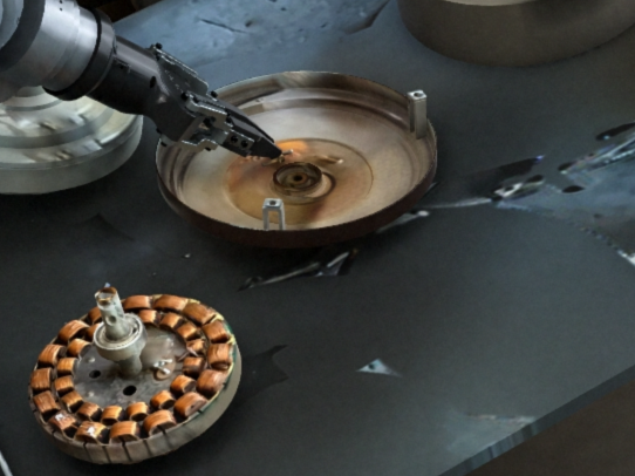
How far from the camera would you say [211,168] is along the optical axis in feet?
6.616

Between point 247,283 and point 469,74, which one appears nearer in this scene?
point 247,283

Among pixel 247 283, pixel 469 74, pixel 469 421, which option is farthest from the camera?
pixel 469 74

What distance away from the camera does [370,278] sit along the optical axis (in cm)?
192.5

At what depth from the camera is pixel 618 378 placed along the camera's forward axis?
1.803 meters

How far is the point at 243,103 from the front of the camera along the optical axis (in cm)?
206.5

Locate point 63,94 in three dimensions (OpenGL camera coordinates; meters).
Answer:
(-0.177, 0.100, -1.891)

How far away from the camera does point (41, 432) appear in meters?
1.879

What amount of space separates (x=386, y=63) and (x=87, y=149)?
0.252 metres

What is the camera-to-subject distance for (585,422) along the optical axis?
2797mm

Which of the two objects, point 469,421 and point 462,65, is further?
point 462,65

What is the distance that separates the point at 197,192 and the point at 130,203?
78 mm

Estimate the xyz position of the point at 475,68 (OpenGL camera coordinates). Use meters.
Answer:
(0.121, 0.130, -2.079)

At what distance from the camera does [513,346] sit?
1.842 m

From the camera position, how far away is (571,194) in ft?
6.385

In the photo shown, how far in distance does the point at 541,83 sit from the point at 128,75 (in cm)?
33.5

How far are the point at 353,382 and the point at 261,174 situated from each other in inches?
9.05
